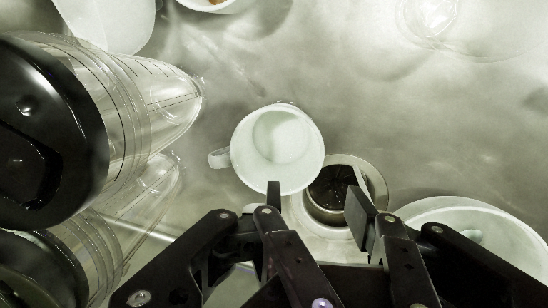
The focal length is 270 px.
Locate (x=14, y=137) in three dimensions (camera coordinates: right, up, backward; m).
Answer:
(-0.114, 0.007, -0.118)

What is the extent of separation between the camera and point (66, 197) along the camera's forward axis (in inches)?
5.06

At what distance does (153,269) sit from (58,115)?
0.083m

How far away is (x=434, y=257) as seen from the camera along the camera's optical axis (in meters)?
0.114

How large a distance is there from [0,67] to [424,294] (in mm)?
175

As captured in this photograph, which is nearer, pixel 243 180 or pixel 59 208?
pixel 59 208

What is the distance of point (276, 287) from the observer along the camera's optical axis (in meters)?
0.082

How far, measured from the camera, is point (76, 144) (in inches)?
4.72

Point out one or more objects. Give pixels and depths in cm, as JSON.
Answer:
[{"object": "white mug", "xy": [300, 143], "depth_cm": 25.0}]

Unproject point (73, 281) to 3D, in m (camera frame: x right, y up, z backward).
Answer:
(-0.124, -0.079, -0.167)

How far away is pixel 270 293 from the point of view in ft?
0.262

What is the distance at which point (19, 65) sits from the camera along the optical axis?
0.111m

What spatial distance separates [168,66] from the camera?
24.0 centimetres

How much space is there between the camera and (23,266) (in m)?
0.143

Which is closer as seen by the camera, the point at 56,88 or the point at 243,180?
the point at 56,88

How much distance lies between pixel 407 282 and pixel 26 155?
0.524ft

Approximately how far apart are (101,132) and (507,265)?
17.6cm

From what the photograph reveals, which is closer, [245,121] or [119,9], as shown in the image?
[119,9]
